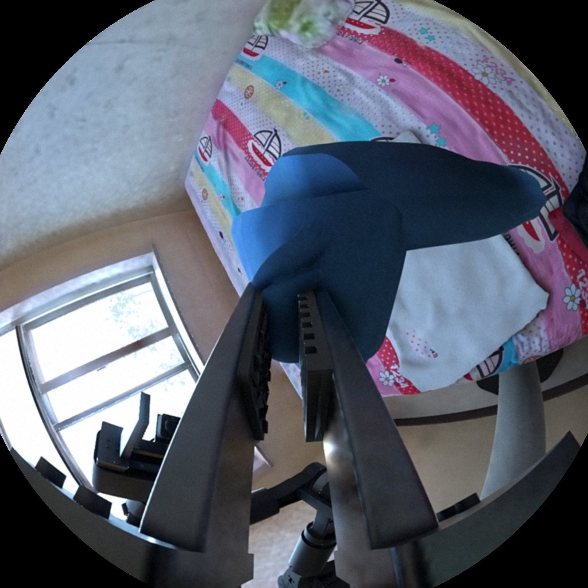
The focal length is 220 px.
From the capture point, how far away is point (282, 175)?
11.3 centimetres

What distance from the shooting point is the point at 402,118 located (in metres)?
0.373

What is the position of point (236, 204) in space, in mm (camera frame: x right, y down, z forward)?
(-247, -388, 894)

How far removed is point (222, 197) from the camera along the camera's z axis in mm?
953

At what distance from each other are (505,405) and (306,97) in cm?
113.5

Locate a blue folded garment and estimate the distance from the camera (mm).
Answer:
(344, 215), 54 mm

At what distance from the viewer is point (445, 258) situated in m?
0.421

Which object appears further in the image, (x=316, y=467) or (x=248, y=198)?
(x=248, y=198)

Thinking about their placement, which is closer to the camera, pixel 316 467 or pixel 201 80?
pixel 316 467

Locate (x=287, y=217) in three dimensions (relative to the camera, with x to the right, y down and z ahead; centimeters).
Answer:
(-0.2, -2.2, 6.2)

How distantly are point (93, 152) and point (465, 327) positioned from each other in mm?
1594

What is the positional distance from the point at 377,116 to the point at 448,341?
597 millimetres

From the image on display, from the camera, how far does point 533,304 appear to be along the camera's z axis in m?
0.286

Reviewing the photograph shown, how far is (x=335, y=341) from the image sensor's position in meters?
0.039

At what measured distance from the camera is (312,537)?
250 millimetres

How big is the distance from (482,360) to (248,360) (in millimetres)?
602

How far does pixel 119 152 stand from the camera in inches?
28.76
